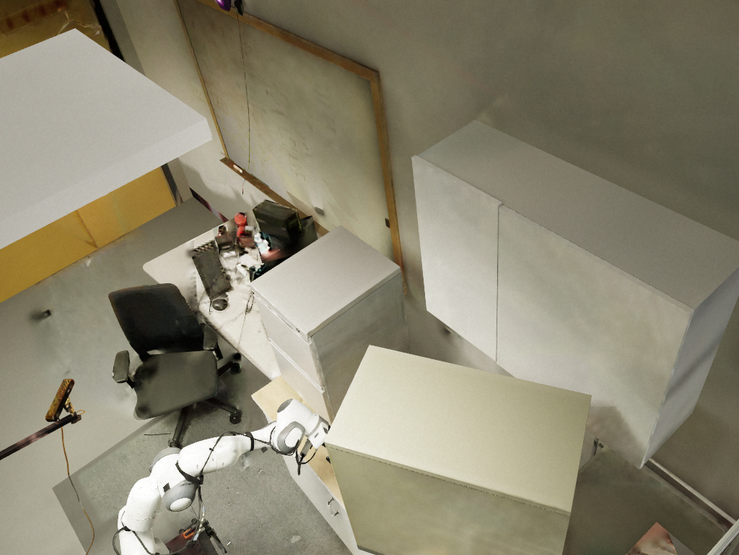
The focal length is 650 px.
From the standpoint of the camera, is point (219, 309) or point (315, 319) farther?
point (219, 309)

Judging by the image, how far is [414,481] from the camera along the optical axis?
191.0 centimetres

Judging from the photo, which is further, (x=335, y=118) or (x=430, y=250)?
(x=335, y=118)

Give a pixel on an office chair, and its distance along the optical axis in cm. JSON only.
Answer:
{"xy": [159, 320], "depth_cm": 365.8}

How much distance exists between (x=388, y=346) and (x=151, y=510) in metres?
1.123

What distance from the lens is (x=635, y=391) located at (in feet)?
6.190

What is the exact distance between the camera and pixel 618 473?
2.572m

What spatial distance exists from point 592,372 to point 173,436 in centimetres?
272.3

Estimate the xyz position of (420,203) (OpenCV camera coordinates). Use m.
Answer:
(0.176, -0.255, 2.256)

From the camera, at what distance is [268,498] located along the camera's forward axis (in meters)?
3.643

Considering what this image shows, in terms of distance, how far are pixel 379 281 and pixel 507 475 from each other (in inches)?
37.62

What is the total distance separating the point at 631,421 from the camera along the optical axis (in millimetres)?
1984

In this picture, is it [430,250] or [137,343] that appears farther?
[137,343]

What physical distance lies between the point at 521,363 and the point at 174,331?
7.133ft

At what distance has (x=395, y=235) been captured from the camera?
3.164 m

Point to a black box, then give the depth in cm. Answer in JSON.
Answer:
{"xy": [283, 223], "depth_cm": 347.9}

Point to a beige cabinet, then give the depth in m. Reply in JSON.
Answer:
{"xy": [442, 483], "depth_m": 1.852}

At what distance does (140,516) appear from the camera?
215.5cm

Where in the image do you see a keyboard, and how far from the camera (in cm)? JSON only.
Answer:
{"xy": [211, 274], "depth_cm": 389.8}

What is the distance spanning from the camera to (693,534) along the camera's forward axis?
2378 millimetres

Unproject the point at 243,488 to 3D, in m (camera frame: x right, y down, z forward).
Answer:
(-0.713, 1.196, 3.702)
